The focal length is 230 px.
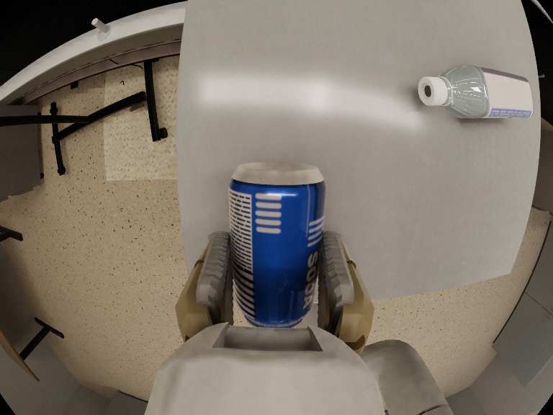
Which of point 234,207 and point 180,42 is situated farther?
point 180,42

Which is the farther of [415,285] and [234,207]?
[415,285]

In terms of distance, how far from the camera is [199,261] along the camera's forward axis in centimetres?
12.7

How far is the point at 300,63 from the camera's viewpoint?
7.65 inches

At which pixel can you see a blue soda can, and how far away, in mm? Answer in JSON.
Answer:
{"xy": [281, 208], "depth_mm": 124}

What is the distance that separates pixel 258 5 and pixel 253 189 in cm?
20.6

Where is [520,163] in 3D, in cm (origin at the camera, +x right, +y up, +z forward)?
(39.9, 7.3, 21.8)

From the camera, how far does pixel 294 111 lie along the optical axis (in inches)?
8.20

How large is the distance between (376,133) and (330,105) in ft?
0.183

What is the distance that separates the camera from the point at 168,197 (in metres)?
1.131

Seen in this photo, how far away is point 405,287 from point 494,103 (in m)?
0.258

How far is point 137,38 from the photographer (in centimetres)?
54.8

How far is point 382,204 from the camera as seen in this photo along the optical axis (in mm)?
236

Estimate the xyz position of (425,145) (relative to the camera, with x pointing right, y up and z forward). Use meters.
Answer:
(0.169, 0.071, 0.216)

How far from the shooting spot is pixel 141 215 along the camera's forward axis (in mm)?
1157

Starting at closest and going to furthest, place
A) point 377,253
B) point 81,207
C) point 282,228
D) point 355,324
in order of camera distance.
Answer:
point 355,324 < point 282,228 < point 377,253 < point 81,207

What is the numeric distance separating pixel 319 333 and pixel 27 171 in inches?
75.36

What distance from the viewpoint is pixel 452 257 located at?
0.259 metres

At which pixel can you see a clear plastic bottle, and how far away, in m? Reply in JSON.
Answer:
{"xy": [504, 101], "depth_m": 0.141}
